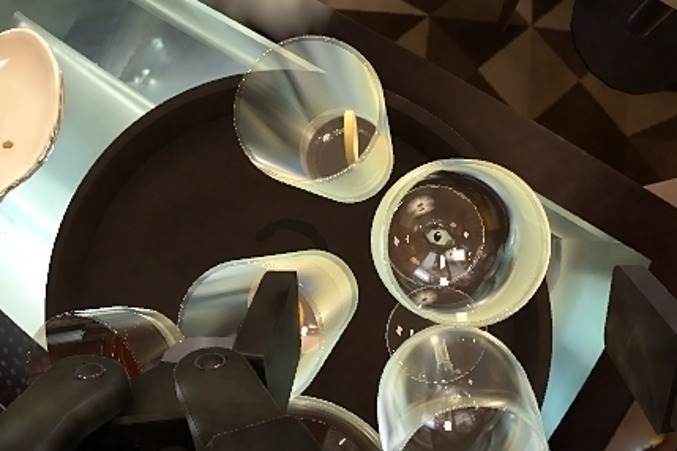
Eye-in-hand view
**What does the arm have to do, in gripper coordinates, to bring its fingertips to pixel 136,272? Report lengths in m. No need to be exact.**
left: 0.20 m / down: 0.10 m / forward: 0.23 m

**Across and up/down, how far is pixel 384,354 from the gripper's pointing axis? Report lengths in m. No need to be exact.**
left: 0.02 m / down: 0.14 m

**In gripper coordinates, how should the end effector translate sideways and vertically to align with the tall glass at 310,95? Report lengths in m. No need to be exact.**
left: 0.06 m / up: 0.03 m

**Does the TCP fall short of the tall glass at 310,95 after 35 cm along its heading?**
nope

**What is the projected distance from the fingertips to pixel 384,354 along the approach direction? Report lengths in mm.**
213 mm

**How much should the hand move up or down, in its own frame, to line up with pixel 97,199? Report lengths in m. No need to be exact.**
down: 0.05 m

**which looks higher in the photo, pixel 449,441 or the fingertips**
the fingertips

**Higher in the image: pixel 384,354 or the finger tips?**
the finger tips

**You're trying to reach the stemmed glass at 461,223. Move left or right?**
right

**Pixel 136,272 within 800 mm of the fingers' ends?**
yep

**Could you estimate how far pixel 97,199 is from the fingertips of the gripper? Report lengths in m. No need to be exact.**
0.33 m

